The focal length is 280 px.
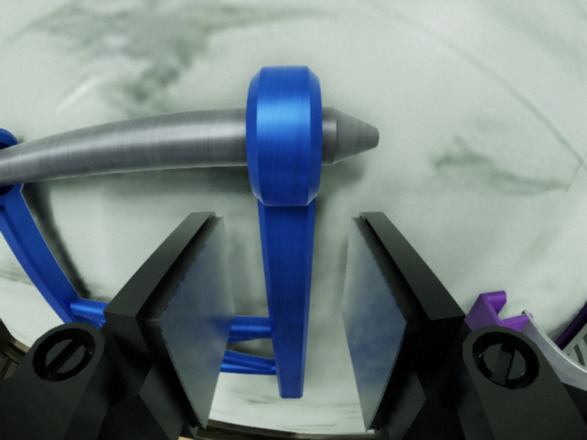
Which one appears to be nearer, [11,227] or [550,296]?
[11,227]

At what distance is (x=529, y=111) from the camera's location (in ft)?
0.197

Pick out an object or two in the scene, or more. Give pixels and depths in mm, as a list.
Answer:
- grey rod (90,155): 49 mm
- trestle (290,185): 45 mm

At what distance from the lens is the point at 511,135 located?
65 millimetres

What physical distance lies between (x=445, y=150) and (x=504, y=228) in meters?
0.044

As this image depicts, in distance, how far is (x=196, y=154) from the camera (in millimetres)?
50

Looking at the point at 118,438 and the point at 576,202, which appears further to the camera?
the point at 576,202

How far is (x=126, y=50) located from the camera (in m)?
0.054

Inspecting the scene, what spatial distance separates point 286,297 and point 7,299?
204 mm

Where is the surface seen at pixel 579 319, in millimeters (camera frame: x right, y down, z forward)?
(216, 75, 122)

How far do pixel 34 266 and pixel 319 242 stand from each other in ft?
0.346

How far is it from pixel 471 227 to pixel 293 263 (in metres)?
0.063

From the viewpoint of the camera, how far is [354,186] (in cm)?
7.5

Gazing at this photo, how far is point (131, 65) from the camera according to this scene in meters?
0.056

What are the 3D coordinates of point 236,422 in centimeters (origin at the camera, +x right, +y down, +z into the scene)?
(-4.7, 16.9, 18.8)

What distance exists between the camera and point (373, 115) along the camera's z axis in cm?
6.5

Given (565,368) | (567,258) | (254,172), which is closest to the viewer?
(254,172)

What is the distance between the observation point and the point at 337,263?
9.0cm
